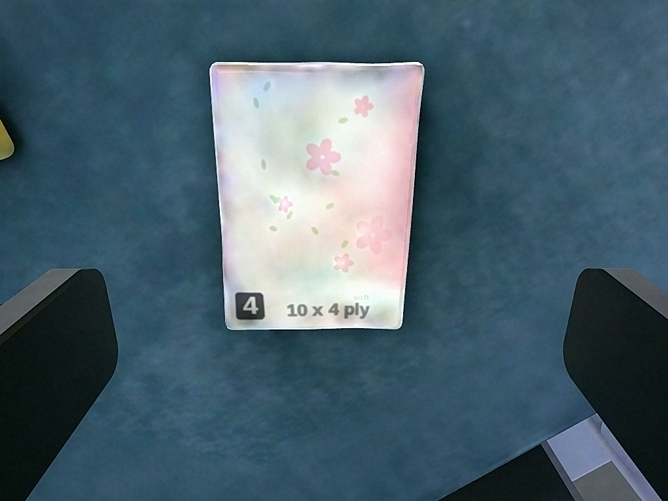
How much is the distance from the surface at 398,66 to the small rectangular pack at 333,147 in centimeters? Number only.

2.5

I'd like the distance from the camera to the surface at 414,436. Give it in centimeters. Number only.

18.3

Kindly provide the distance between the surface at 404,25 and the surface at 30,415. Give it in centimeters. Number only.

12.5

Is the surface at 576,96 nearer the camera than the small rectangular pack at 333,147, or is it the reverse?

small rectangular pack at 333,147

